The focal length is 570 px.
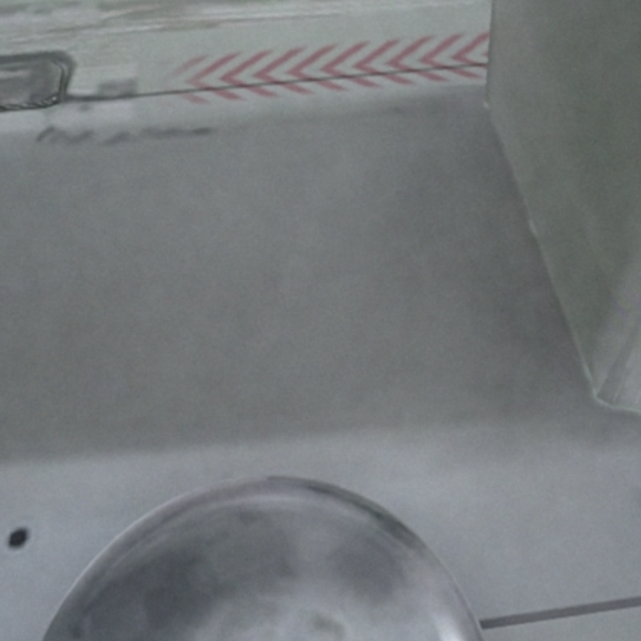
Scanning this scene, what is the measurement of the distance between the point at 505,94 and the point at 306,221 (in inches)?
2.76

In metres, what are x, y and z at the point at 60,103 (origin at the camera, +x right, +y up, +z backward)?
(-0.089, 0.074, -0.208)

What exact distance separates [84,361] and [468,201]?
0.393 feet

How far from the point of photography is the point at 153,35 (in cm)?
22.8

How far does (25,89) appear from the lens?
208 mm

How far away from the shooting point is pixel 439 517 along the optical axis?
12.7 cm

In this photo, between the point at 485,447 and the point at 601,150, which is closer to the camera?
the point at 601,150

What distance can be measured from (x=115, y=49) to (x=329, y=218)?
0.115m

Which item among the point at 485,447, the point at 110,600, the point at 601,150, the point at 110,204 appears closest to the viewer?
the point at 110,600

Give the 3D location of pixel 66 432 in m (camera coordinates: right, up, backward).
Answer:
(-0.062, -0.028, -0.141)

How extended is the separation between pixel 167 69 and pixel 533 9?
0.432 ft

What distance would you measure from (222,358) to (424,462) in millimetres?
58

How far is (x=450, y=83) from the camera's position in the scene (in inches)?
8.18

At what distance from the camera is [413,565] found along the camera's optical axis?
82mm

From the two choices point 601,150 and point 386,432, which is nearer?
point 601,150

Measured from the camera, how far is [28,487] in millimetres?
134

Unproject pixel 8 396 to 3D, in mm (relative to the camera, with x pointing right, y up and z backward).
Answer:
(-79, -20, -147)

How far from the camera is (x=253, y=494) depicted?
8.8 centimetres

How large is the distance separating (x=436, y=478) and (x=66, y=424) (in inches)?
3.60

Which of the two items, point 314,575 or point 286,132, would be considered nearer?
point 314,575

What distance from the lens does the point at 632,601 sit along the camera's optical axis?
0.116m

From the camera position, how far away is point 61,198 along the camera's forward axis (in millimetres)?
183

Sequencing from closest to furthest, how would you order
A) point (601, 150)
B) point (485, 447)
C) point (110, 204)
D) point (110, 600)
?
point (110, 600), point (601, 150), point (485, 447), point (110, 204)
